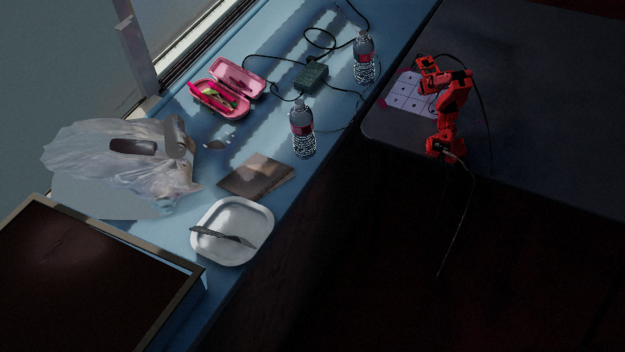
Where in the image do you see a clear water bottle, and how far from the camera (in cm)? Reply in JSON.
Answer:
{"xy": [302, 121], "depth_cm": 146.7}

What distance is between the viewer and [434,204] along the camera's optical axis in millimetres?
2282

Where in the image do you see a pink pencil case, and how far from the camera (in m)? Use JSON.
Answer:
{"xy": [247, 87], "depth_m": 1.777}

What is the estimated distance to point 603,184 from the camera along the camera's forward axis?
1.401m

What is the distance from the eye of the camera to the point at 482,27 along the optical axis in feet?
6.151

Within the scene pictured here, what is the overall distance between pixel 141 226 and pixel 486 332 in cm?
122.1

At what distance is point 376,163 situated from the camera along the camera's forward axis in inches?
82.92

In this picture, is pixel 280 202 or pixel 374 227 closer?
pixel 280 202

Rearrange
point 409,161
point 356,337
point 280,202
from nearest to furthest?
point 280,202 < point 356,337 < point 409,161

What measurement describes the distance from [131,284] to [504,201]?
157.6 centimetres

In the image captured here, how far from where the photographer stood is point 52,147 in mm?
1513

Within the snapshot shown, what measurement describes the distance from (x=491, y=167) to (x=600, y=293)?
0.871 meters

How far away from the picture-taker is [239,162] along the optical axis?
5.260 feet

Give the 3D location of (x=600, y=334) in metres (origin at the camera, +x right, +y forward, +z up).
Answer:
(0.986, 1.871, -0.541)

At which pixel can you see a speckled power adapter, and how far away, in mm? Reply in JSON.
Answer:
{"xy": [312, 76], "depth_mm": 1775}

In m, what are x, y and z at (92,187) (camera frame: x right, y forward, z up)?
(-0.587, 1.460, -0.029)

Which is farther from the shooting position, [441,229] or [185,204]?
[441,229]

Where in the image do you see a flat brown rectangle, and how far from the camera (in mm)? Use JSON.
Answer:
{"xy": [269, 173], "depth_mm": 1555}

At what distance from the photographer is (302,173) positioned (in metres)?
1.558

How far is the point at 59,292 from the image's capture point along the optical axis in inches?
49.88

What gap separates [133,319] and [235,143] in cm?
63.2
